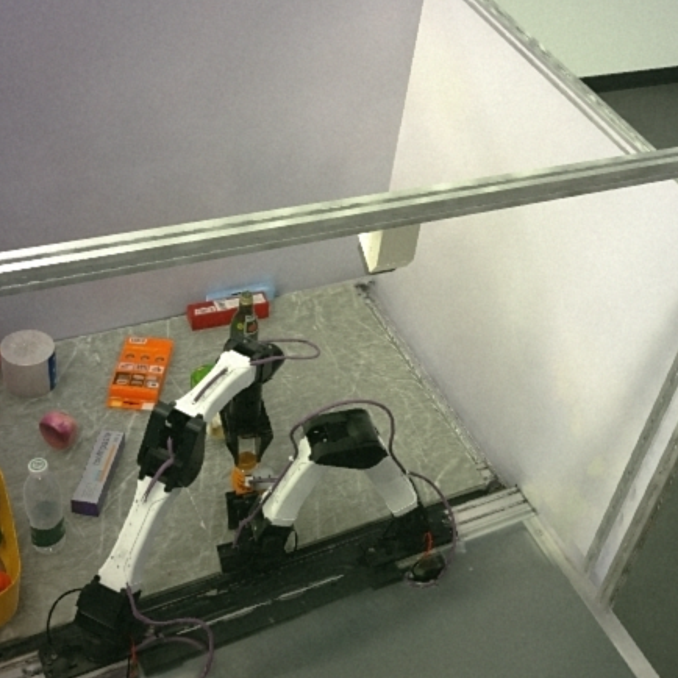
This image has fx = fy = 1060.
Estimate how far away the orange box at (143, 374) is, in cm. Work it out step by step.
Actual size ~ 11.1 cm
Opposite edges: (116, 367), (165, 380)
Size in pixels = sqrt((165 - 116)**2 + (380 - 367)**2) = 51 px
Distance = focal length * actual size / size in pixels = 1060 * 11.1 / 51 = 230.7 cm
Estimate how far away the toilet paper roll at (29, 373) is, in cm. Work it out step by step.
Actual size ~ 14.5 cm
Opposite edges: (25, 329), (32, 398)
Size in pixels = sqrt((32 - 25)**2 + (398 - 329)**2) = 69 px
Distance = focal length * actual size / size in pixels = 1060 * 14.5 / 69 = 222.8 cm
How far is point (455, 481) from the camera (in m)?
2.29
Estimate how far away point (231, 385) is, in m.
1.85
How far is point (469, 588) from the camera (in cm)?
209.2
